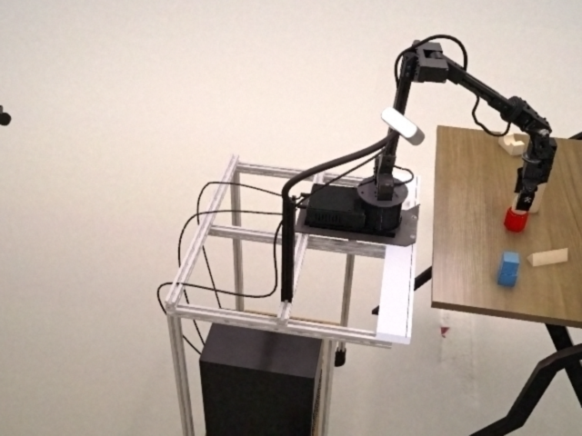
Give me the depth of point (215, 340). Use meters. 1.49 meters
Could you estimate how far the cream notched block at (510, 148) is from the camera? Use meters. 1.63 meters
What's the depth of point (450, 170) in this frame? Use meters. 1.58 meters
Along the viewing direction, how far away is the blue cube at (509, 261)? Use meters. 1.26 meters
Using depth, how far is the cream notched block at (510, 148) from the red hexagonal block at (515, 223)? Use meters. 0.30 meters
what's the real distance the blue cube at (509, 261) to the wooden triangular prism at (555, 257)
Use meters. 0.14 meters
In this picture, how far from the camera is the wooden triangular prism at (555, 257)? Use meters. 1.34 meters
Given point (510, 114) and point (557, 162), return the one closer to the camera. Point (510, 114)
